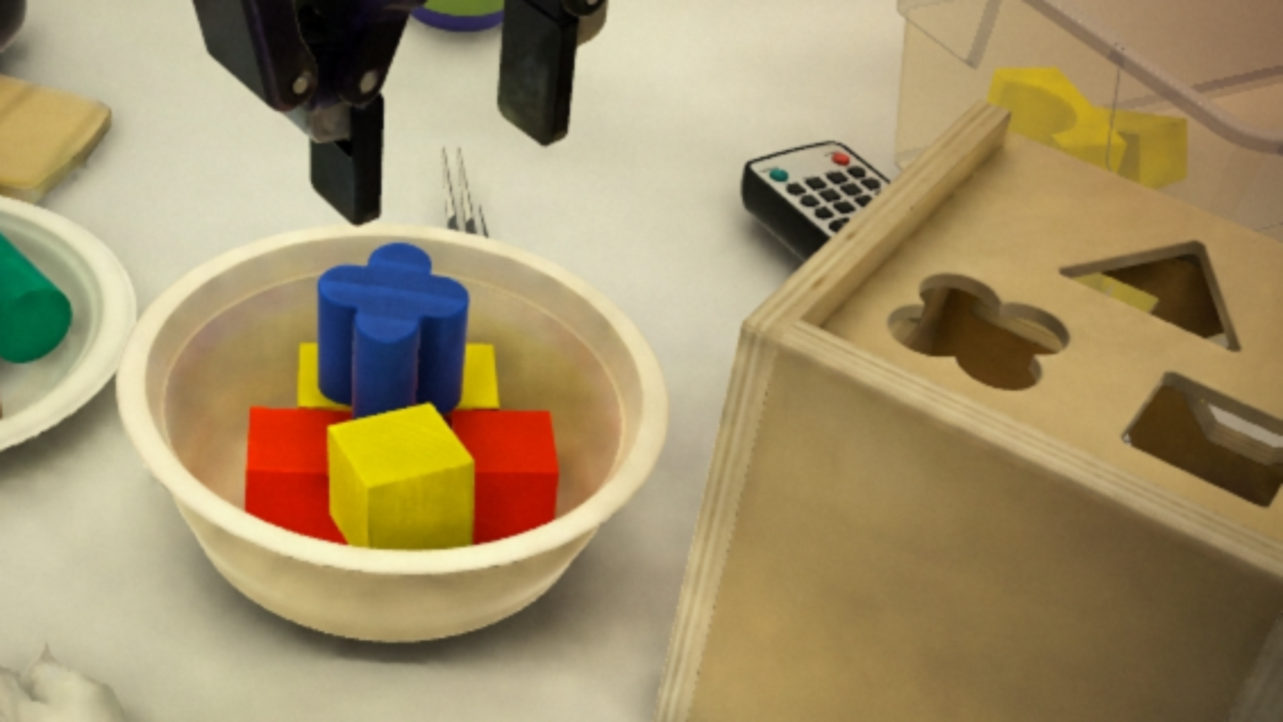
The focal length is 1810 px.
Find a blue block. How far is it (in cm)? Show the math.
Pixel: (378, 312)
Edge pixels: (318, 331), (467, 331)
Size in pixels = 467 - 318 = 149 px
Real size ≈ 4.3 cm
Distance = focal length · real size / size in pixels = 1810 · 4.3 / 149 = 52.2 cm
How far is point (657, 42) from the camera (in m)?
0.81
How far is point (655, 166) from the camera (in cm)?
72.9
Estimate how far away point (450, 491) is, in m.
0.47
